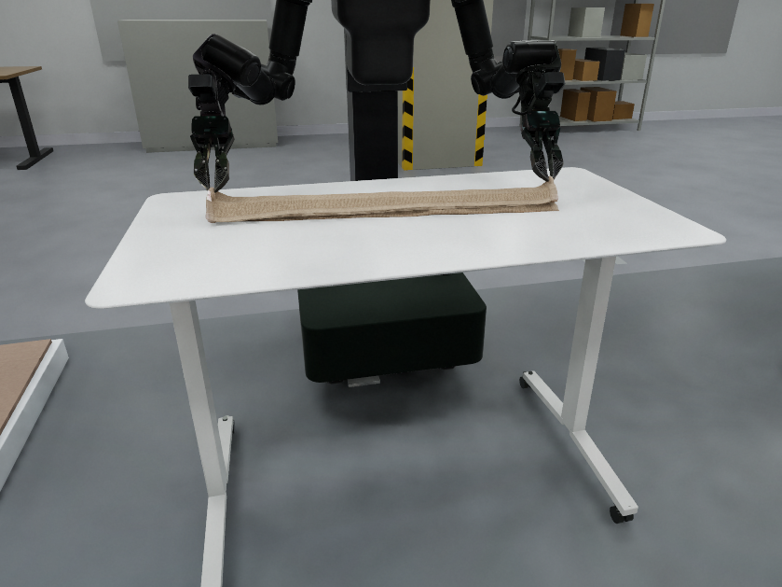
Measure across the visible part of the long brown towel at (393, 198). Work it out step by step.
True size ≈ 78.8 cm
Opposite edges: (206, 205), (557, 193)
Apparent size = √((557 − 206)² + (205 − 193)²) = 351 px
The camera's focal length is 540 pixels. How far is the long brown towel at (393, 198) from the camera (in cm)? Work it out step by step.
Depth = focal length × true size / apparent size = 540 × 78.8 / 351 = 121.2 cm
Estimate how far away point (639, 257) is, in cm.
294.2
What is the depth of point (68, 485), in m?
1.516
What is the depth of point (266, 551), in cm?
133.8
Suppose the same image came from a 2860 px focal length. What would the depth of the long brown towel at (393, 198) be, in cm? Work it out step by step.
Depth = focal length × true size / apparent size = 2860 × 78.8 / 351 = 642.1 cm
